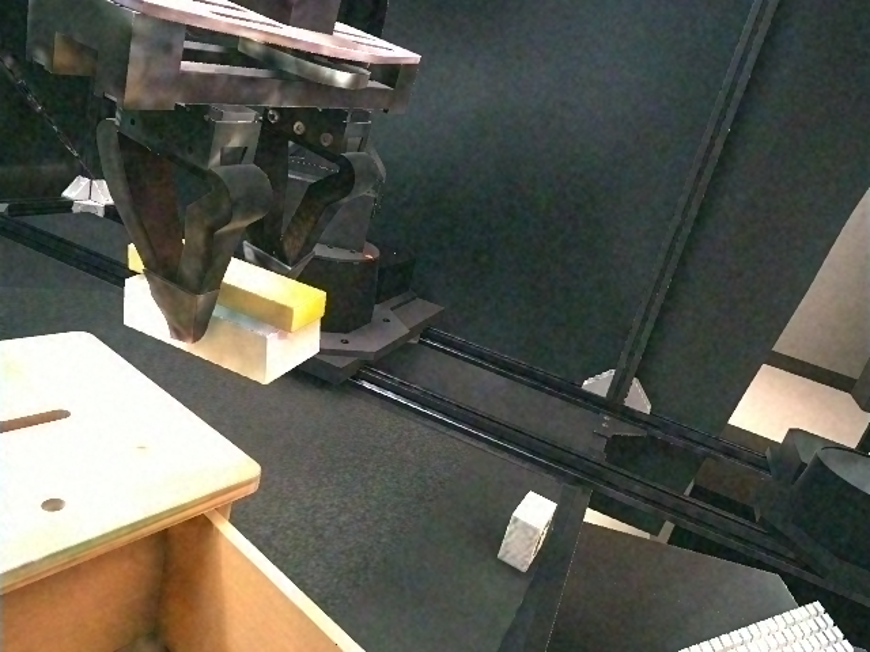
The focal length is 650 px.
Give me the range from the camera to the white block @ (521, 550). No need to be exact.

Roughly 42 cm

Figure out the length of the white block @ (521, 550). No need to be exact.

Roughly 5 cm

